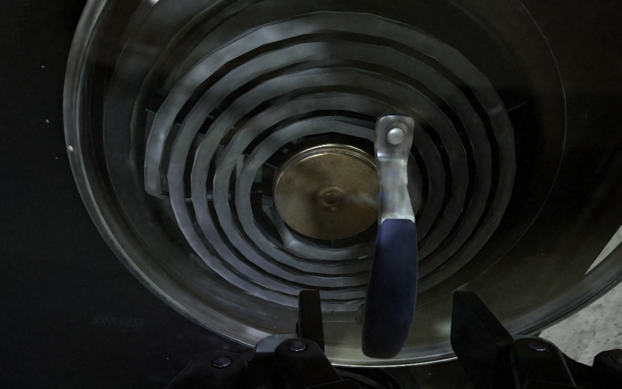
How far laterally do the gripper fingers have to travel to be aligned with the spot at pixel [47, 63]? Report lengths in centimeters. 14.9 centimeters to the left.
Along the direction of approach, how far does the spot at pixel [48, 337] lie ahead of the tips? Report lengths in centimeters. Roughly 16.4 centimeters.
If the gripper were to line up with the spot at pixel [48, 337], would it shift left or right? Left.
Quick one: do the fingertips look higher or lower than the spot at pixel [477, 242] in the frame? Lower.
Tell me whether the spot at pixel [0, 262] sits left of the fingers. Yes.
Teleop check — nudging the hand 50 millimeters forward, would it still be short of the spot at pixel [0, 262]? Yes.
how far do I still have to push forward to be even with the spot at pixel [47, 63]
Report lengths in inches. Roughly 2.8 inches.
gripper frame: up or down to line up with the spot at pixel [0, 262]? Down.
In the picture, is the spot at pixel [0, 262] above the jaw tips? Yes.
